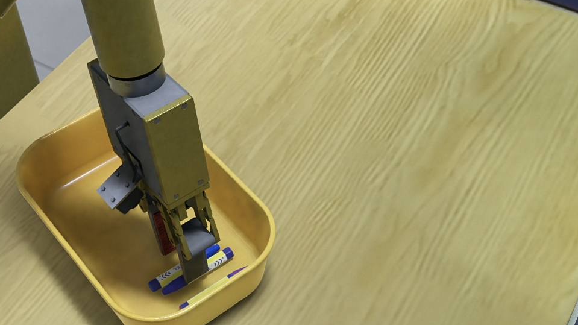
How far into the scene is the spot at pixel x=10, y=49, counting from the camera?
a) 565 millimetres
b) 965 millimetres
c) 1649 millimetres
b)
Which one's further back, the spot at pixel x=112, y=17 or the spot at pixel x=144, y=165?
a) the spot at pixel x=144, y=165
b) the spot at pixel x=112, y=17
a)
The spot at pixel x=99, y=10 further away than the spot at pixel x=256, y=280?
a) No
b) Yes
a)
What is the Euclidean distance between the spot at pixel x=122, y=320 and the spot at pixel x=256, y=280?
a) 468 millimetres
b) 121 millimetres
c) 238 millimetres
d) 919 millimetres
b)
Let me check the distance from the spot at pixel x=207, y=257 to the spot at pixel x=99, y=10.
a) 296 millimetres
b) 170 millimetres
a)
